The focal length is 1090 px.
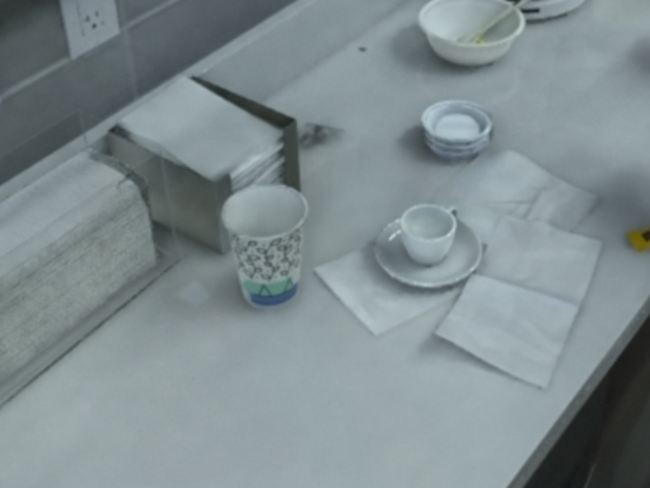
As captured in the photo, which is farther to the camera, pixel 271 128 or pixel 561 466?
pixel 271 128

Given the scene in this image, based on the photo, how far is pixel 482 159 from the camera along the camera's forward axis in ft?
4.50

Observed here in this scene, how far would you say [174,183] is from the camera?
1.25 meters

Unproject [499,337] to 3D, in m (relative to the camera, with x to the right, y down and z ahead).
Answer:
(0.183, 0.097, 1.153)

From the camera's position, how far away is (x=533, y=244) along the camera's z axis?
125.5 cm

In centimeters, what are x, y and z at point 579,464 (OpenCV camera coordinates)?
(28.6, 24.6, 124.3)

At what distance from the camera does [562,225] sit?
1282mm

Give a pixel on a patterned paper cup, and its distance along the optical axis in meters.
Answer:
(259, 227), 1.208 meters

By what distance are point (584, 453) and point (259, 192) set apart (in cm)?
46.8

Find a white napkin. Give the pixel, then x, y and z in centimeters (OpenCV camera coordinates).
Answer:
(533, 333), at (21.9, 9.3, 115.6)

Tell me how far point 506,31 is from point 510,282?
1.685 ft

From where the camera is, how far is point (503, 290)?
1.19 metres

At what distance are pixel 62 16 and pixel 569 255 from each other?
0.62 metres

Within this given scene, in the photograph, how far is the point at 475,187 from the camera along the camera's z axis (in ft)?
4.39

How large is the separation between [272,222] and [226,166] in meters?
0.09

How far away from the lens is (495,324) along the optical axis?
1166 mm

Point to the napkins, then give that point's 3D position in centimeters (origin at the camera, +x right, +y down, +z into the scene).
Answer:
[224,140], at (-11.4, -11.8, 125.3)

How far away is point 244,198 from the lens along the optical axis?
1178mm

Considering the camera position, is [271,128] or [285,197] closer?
[285,197]
